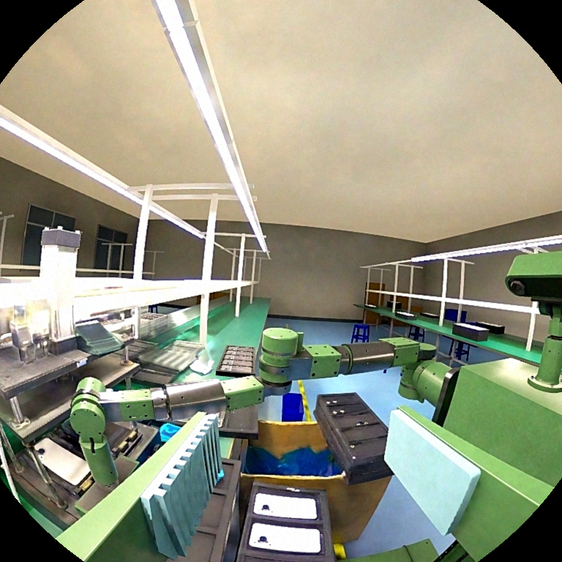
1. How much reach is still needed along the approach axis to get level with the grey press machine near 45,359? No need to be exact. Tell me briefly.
Around 0.17 m forward.
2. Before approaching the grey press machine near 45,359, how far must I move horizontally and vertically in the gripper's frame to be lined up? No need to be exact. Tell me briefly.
Move the gripper 0.40 m left and 0.05 m down.
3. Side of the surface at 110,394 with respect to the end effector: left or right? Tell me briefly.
Left, no doubt.
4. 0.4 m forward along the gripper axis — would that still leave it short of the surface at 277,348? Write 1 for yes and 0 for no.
0
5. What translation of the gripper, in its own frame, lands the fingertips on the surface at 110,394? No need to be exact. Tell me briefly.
It's 0.26 m left, 0.08 m down and 0.20 m forward.
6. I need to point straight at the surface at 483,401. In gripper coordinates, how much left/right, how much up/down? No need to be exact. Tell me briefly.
The gripper should go 0.28 m right and 0.09 m down.
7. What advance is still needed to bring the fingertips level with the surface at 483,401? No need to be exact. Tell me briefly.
I'd say 0.16 m.
